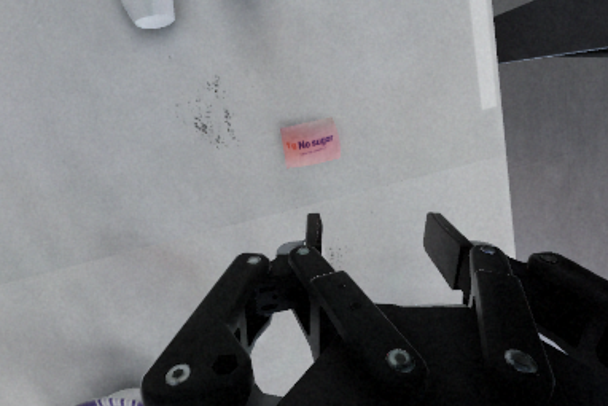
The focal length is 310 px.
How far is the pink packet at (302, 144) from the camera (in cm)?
25.6
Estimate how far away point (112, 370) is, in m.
0.330
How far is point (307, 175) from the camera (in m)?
0.265
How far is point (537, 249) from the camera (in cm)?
123.2
